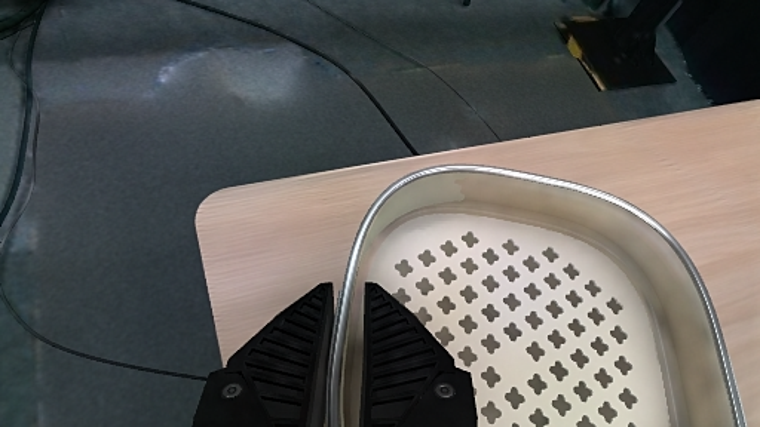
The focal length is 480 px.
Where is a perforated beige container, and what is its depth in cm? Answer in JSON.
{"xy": [692, 386], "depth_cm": 18.3}
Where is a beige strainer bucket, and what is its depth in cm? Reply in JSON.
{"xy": [414, 194], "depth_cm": 19.7}
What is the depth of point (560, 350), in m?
0.19
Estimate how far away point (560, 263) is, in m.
0.21
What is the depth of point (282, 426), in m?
0.12
